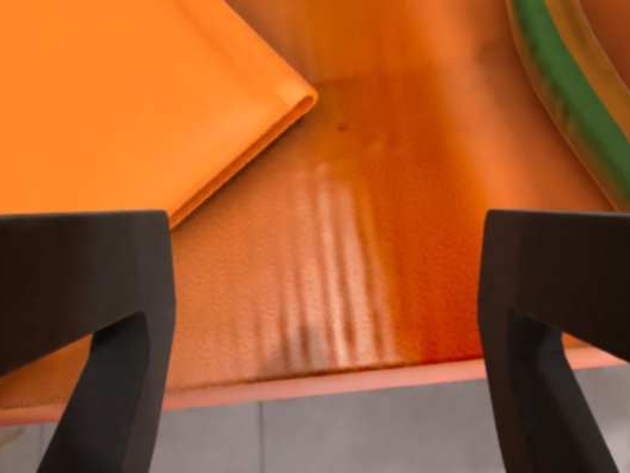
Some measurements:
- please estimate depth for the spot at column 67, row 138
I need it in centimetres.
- about 16.6 cm
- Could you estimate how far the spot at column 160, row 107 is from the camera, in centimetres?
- about 16.4 cm
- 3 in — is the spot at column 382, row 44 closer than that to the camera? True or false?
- false
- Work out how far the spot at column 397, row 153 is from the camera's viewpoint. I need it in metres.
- about 0.167 m
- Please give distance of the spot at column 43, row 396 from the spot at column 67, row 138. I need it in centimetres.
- about 5.4 cm
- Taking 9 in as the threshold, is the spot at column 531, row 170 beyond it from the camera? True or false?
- false
